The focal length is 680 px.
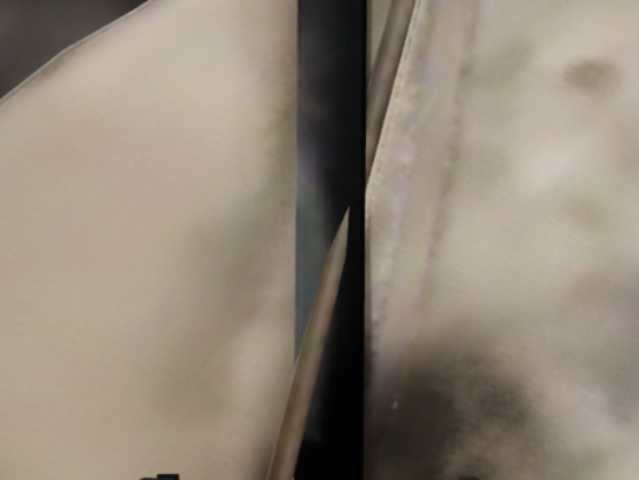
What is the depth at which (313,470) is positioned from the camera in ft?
0.49

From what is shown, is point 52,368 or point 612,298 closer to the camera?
point 52,368

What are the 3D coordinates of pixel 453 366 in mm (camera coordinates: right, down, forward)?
(33, 31, 171)

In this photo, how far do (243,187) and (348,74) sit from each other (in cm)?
3.6

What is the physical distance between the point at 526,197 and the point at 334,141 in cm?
5.4

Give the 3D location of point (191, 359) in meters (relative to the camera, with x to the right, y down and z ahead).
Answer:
(-0.030, 0.028, 0.160)

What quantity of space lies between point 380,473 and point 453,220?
0.210ft

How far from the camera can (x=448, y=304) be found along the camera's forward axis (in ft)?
0.56

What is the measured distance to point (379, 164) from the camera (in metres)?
0.16

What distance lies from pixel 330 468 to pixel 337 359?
0.078ft

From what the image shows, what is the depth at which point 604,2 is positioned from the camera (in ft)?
0.56

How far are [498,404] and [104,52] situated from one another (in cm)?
12.7

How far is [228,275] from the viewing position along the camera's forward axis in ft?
0.52

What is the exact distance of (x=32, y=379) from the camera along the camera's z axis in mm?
154

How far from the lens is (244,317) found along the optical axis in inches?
6.34

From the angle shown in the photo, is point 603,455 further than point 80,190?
Yes

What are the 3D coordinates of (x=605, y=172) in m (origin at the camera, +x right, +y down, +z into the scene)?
(0.072, -0.017, 0.173)

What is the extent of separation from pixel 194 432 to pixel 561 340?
93 mm

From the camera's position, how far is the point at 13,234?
5.94 inches

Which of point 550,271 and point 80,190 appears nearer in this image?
point 80,190

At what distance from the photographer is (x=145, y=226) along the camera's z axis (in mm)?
156
